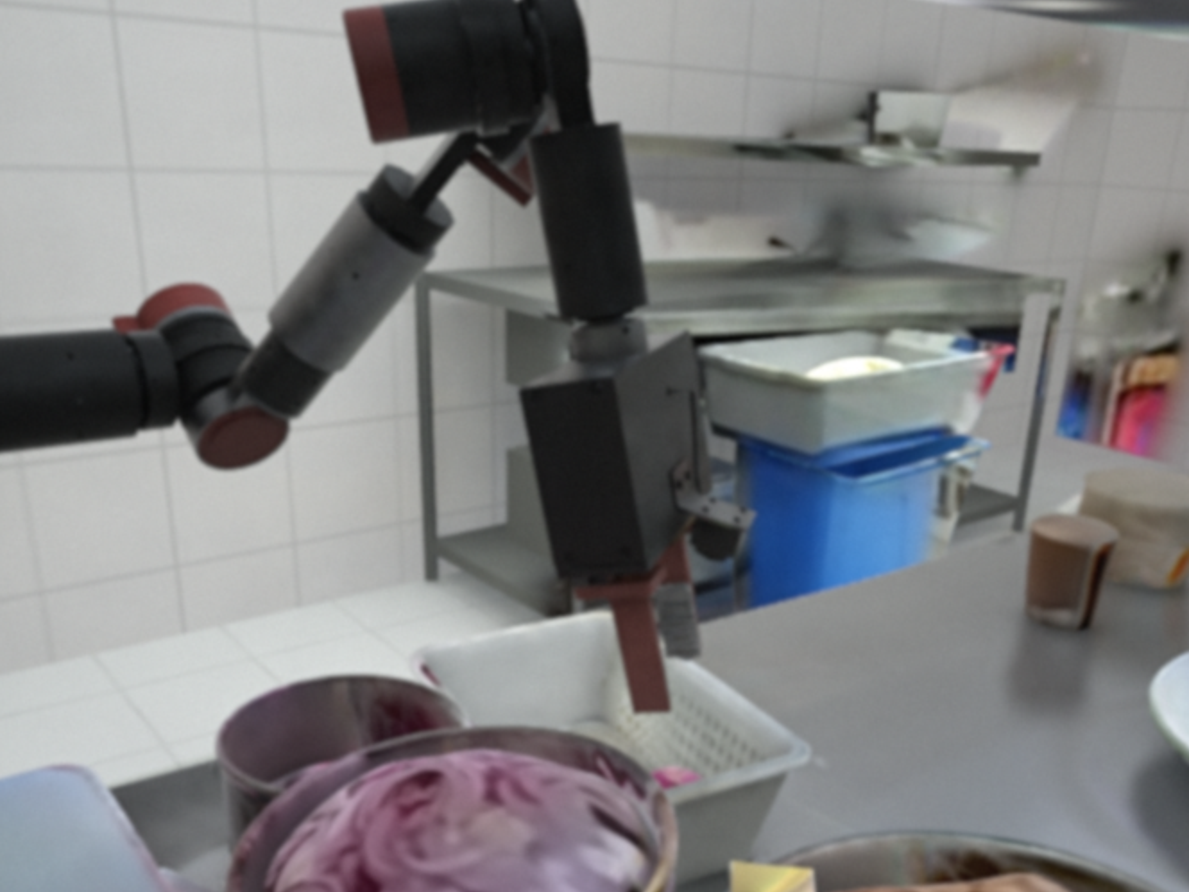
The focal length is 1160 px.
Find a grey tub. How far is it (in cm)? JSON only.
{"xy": [779, 391], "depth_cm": 246.8}
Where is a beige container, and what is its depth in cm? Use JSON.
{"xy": [1148, 513], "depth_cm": 103.9}
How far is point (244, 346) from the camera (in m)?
0.893
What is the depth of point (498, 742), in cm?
52.6
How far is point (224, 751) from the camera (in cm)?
58.1
